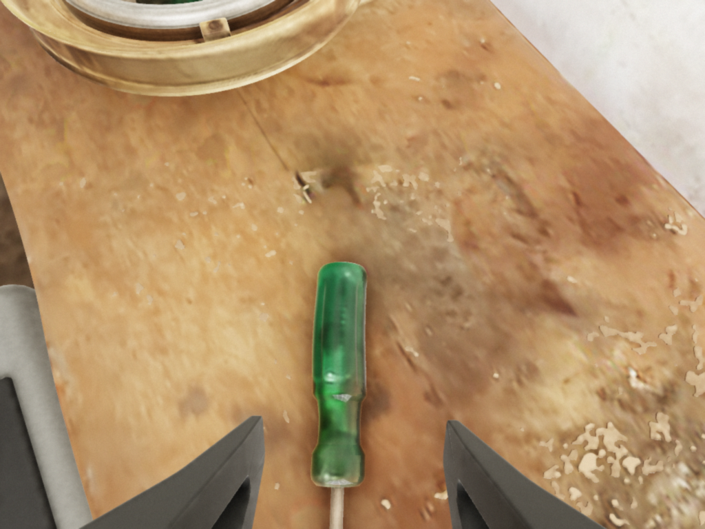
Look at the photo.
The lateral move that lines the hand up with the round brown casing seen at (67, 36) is 15.2 centimeters to the left.
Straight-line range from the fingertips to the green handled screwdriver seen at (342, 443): 6.5 centimeters.
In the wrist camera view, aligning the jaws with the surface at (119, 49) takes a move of 11.1 centimeters to the left and 11.2 centimeters up.
